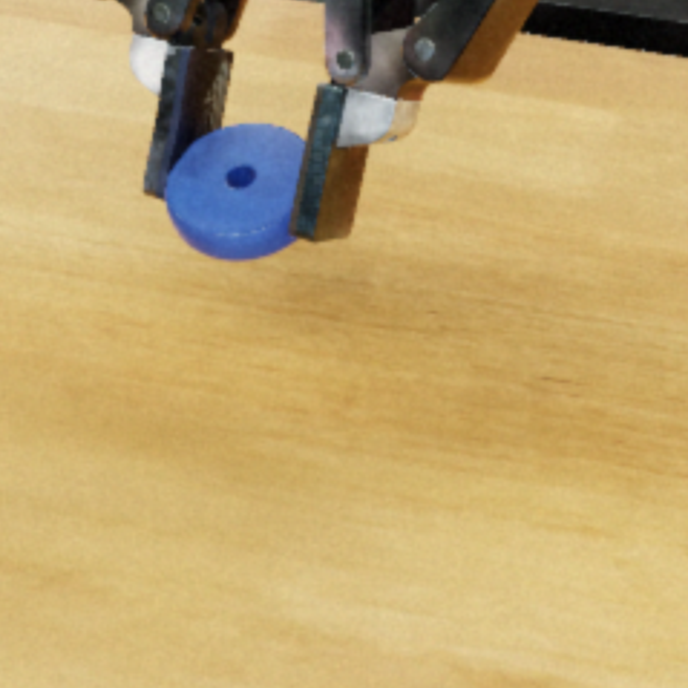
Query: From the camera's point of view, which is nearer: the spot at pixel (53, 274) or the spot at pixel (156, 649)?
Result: the spot at pixel (156, 649)
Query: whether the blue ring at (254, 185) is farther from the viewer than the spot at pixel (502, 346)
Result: no
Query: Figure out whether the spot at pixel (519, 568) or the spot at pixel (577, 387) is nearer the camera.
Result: the spot at pixel (519, 568)
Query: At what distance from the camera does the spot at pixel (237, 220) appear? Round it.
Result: 15 inches
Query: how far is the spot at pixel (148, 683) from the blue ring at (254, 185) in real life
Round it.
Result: 5 inches
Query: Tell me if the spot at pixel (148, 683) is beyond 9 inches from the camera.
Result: yes
